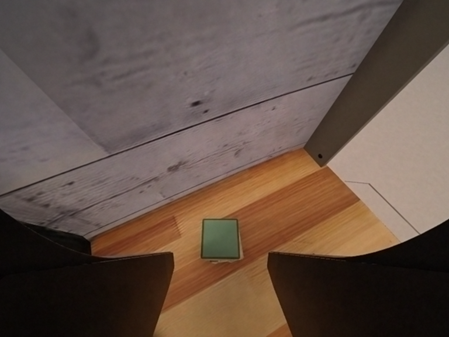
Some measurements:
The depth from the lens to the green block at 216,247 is 0.130 metres.
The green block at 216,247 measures 0.029 metres across.
